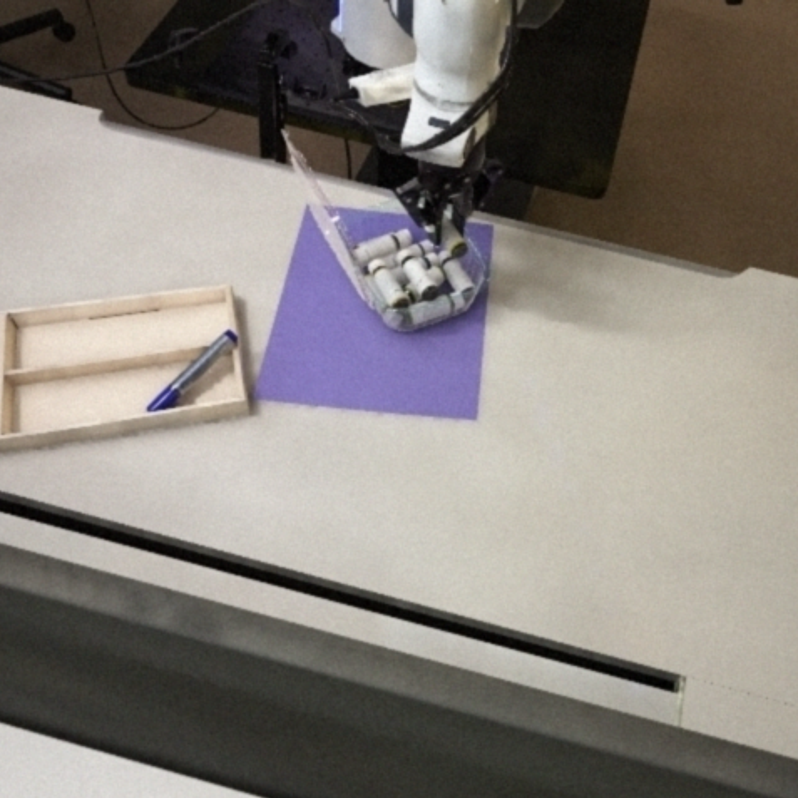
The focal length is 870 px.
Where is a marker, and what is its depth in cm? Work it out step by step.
Location: (193, 375)
Edge pixels: (174, 391), (234, 333)
Size in the image = √((234 − 174)² + (391 − 333)²) = 83 px
Real size ≈ 9.3 cm
Distance from the camera = focal length × real size / size in the image = 870 × 9.3 / 83 = 97.5 cm
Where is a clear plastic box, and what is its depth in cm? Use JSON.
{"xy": [480, 268], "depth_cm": 108.7}
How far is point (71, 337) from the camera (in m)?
1.029
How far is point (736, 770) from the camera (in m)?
0.433
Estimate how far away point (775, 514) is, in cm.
98.8
